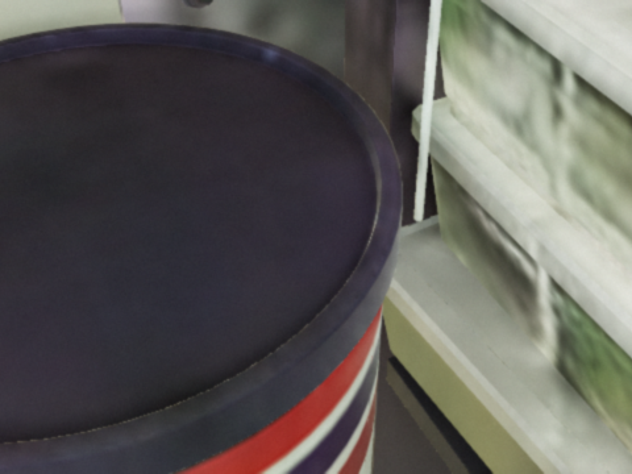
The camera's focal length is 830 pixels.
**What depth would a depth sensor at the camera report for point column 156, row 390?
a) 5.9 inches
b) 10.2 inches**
b

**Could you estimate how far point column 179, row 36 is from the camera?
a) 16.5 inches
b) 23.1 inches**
a

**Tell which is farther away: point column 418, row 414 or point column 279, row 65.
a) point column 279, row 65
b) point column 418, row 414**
b

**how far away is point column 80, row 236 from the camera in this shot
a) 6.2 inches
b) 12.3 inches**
b

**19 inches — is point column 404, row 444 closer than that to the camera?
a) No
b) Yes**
a

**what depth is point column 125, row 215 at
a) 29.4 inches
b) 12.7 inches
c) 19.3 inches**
b

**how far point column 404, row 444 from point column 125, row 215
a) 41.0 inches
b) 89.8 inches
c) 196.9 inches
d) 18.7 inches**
d

